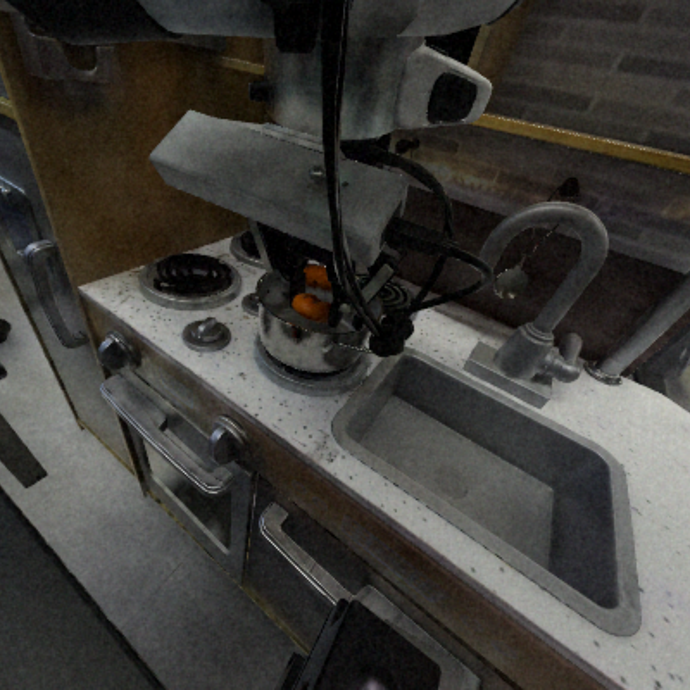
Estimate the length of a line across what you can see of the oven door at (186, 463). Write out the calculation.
Physical size: about 29.4 cm
Opposite edges: (107, 377), (249, 531)
Apparent size = sqrt((249 - 107)^2 + (531 - 377)^2) = 209 px
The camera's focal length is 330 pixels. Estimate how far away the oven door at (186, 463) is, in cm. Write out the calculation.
Depth = focal length * physical size / apparent size = 330 * 29.4 / 209 = 46.4 cm
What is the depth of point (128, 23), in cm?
9.3
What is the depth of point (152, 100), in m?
0.381
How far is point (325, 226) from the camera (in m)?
0.146
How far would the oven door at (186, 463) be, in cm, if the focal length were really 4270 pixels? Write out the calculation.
Depth = focal length * physical size / apparent size = 4270 * 29.4 / 209 = 600.7 cm
